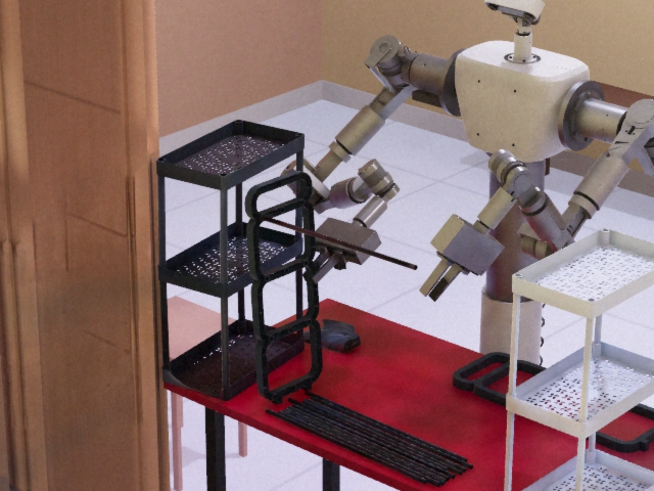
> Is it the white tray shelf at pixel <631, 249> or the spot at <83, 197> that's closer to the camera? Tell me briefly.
The white tray shelf at pixel <631, 249> is nearer the lens.
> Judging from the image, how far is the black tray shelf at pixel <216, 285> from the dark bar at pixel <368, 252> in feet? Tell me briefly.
Estimated: 1.6 feet.
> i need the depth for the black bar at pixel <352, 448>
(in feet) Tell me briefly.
15.7 feet from the camera.
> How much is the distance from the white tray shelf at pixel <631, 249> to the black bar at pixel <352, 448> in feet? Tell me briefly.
Straight line: 2.7 feet.
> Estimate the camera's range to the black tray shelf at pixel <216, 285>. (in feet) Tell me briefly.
I'd say 16.1 feet.
